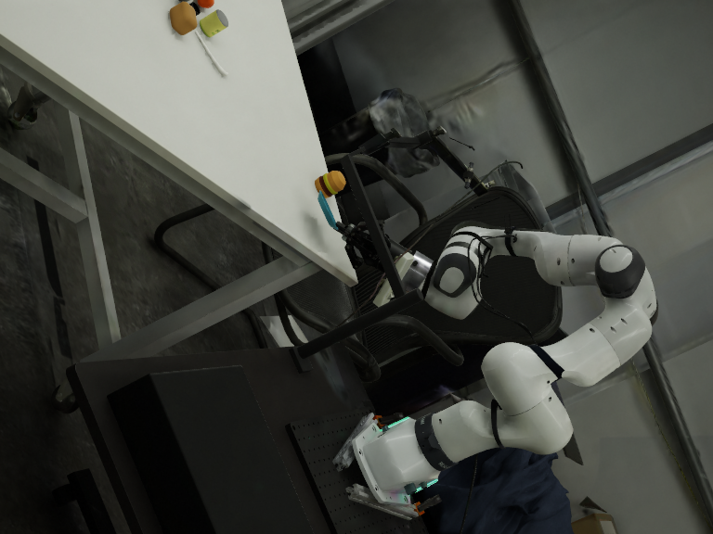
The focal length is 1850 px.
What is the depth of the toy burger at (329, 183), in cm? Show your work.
Actual span ~ 7.1 cm
Opposite edges: (316, 190), (344, 177)
Span in pixels = sqrt((344 - 316)**2 + (190 - 177)**2) = 31 px
Distance = focal length * actual span / span in pixels = 1850 * 7.1 / 31 = 423.7 cm
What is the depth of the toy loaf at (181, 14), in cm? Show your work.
Actual span ~ 6.7 cm
Opposite edges: (180, 2), (185, 34)
Span in pixels = sqrt((185 - 180)**2 + (34 - 2)**2) = 32 px
Distance = focal length * actual span / span in pixels = 1850 * 6.7 / 32 = 387.3 cm
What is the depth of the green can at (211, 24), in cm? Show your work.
Actual span ~ 6.1 cm
Opposite edges: (202, 30), (225, 16)
Span in pixels = sqrt((225 - 202)**2 + (30 - 16)**2) = 27 px
Distance = focal length * actual span / span in pixels = 1850 * 6.1 / 27 = 418.0 cm
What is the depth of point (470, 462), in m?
4.197
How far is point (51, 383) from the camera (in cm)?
444.1
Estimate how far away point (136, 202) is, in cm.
530.7
